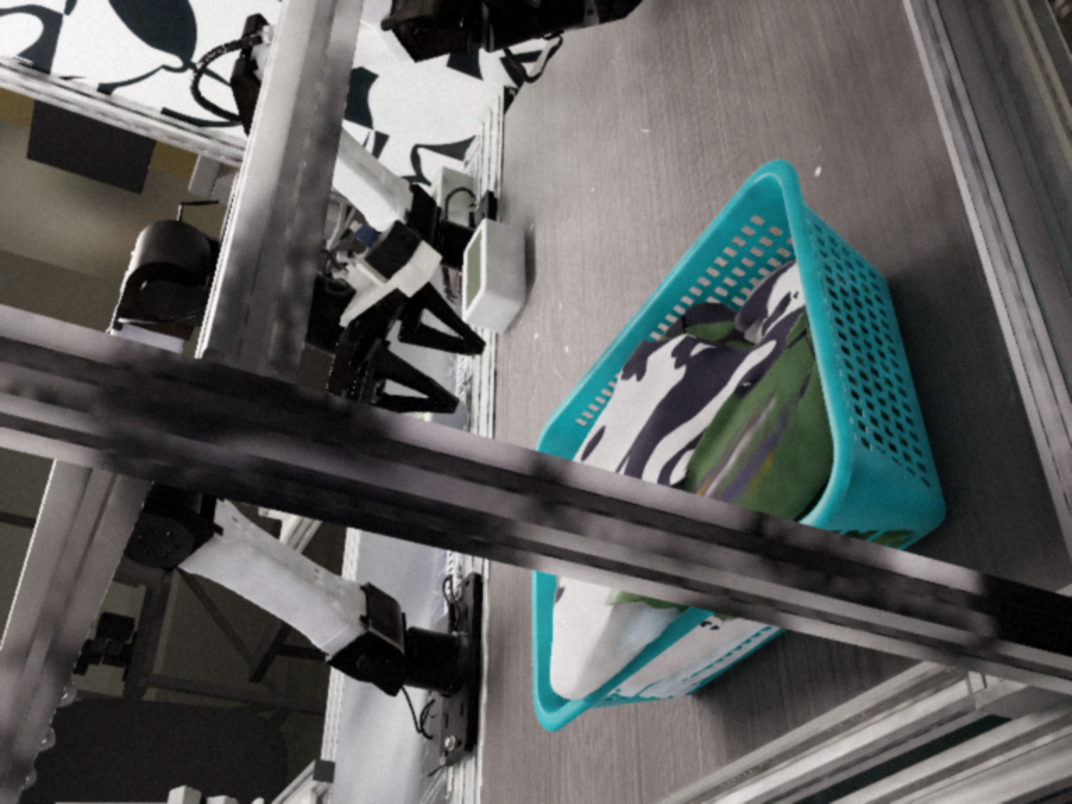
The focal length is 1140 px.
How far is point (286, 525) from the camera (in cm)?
215.1
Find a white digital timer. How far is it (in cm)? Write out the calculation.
Location: (499, 279)
Endpoints: (492, 330), (496, 222)
Span in the image = √((496 - 492)² + (330 - 222)²) = 108 px
Actual span ≈ 14.1 cm
Distance from the camera = focal length · actual span / span in the image = 1140 · 14.1 / 108 = 148.8 cm
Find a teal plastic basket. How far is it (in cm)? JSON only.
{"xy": [906, 499], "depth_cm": 60.9}
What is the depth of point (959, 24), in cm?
83.7
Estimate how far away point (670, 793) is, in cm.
81.4
